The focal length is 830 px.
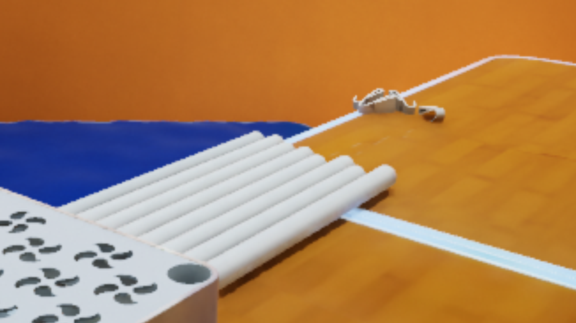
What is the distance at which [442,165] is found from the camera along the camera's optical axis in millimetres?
656

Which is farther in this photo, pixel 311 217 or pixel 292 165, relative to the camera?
pixel 292 165

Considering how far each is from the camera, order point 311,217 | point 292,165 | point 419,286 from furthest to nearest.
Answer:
point 292,165 → point 311,217 → point 419,286

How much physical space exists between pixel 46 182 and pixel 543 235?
4.326ft

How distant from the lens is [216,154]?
605 mm

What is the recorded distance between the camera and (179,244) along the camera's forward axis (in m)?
0.456

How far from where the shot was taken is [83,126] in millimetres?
2096

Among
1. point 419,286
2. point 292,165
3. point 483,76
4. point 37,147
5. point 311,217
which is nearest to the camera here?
point 419,286

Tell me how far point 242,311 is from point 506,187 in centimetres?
26.9

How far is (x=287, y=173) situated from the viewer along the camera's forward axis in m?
0.570

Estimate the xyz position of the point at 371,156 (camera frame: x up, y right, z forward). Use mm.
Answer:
(4, 66, 667)

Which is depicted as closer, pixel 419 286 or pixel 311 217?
pixel 419 286

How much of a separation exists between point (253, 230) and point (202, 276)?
0.551ft

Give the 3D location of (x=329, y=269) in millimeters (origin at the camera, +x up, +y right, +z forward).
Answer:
(-60, 23, 473)

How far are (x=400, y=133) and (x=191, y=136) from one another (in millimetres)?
1336

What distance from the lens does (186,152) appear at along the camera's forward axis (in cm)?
188.6

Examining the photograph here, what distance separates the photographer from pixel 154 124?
2140 mm

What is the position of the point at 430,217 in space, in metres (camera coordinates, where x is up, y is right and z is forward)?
(-0.037, 0.092, 0.553)

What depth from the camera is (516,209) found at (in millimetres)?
576

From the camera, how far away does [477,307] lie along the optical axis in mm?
442

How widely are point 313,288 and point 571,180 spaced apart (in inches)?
10.89

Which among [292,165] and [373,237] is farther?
[292,165]

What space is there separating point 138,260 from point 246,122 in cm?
191.8
